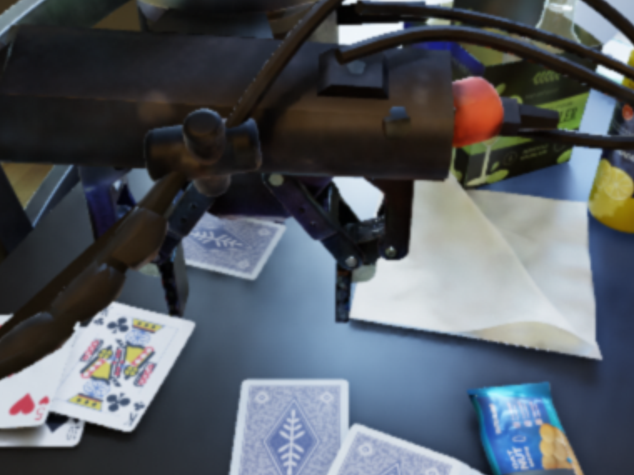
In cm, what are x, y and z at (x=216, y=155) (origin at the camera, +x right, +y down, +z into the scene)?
(-2.5, -2.1, 19.3)

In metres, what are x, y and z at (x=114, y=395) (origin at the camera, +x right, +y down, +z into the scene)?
(-0.117, 0.091, 0.448)

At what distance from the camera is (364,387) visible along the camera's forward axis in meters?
0.456

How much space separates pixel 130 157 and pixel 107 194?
0.123 meters

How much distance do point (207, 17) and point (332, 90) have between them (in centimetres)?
6.0

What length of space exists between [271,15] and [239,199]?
94 mm

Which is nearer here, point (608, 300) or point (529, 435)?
point (529, 435)

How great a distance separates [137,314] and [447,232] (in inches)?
8.83

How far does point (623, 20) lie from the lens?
0.259 metres

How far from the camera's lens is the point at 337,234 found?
1.112 feet

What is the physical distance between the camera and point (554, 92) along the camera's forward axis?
1.898ft

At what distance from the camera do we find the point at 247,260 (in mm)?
540

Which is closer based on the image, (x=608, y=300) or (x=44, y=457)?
(x=44, y=457)

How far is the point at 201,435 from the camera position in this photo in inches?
16.93

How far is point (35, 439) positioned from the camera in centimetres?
42.7

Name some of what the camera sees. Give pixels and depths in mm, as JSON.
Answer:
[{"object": "king face card", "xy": [107, 367], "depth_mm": 465}]

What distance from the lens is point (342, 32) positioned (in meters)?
0.834

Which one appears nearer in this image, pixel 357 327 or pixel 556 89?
pixel 357 327
